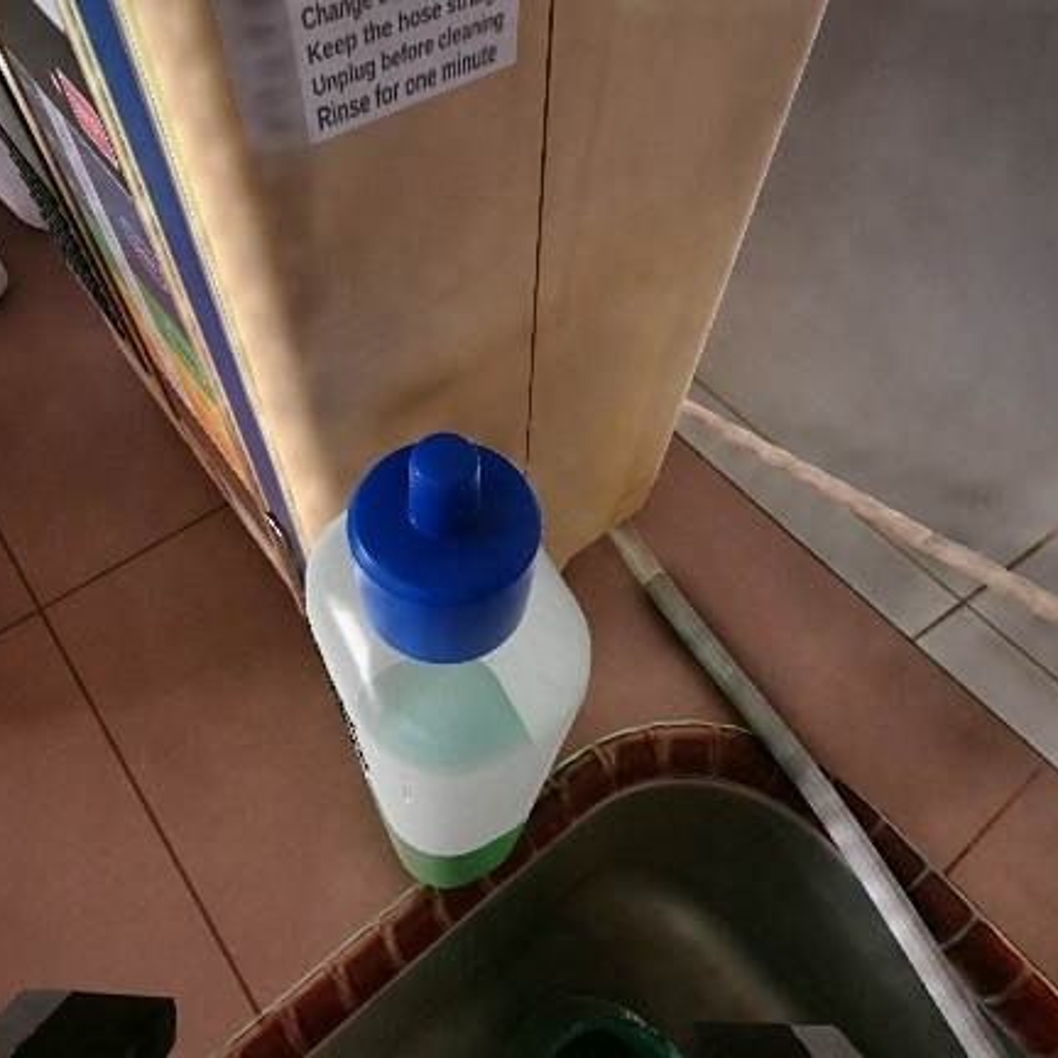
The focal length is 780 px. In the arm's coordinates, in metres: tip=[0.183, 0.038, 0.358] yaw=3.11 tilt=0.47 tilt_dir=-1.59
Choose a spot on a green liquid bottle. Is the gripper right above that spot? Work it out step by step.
Green liquid bottle: at (520, 704)
Going straight down, the gripper lands at: (441, 1010)
Offset right in the picture ~ 0.011 m
Offset up in the picture ~ 0.048 m
Picture right, in the arm's axes = (cos(yaw), sin(yaw)) = (cos(3.11), sin(3.11)) = (-1.000, 0.032)
Picture up, in the arm's axes = (-sin(yaw), cos(yaw)) = (-0.032, -1.000)
Move = offset right * picture right + offset up * picture up = 0.011 * (-1.000, 0.032) + 0.048 * (-0.032, -1.000) = (-0.013, -0.048) m
Target = tip + move = (0.183, 0.038) + (-0.013, -0.048) = (0.170, -0.010) m
Length of the move = sqrt((-0.013)**2 + (-0.048)**2) = 0.050 m
Lined up (within 0.02 m)? 0.050 >= 0.02, so no
